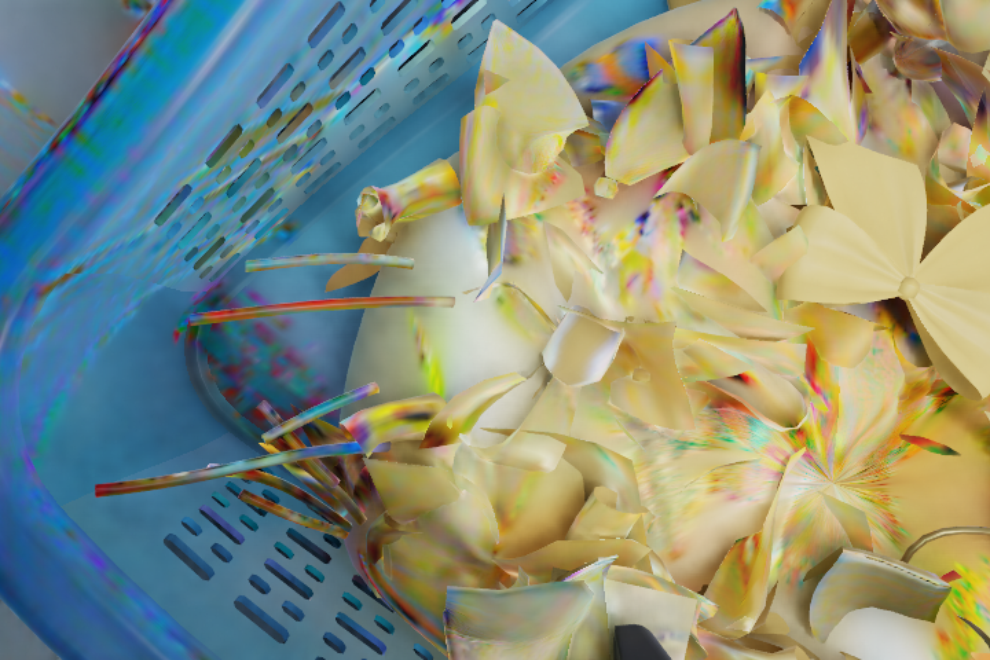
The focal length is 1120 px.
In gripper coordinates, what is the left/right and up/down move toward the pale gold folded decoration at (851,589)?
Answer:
In gripper coordinates, pointing the fingers straight at the pale gold folded decoration at (851,589) calls for a shift of 42mm to the right and 21mm down.
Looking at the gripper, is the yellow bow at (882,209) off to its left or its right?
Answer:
In the photo, the yellow bow at (882,209) is found to the right of the gripper.
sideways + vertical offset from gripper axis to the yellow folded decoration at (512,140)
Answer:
The alignment correction needed for the yellow folded decoration at (512,140) in gripper coordinates is 6mm to the left and 33mm up.
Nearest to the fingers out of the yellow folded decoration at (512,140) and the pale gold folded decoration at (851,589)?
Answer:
Given the yellow folded decoration at (512,140) and the pale gold folded decoration at (851,589), the closer one to the gripper is the pale gold folded decoration.
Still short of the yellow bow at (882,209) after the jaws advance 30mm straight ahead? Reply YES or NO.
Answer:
YES.
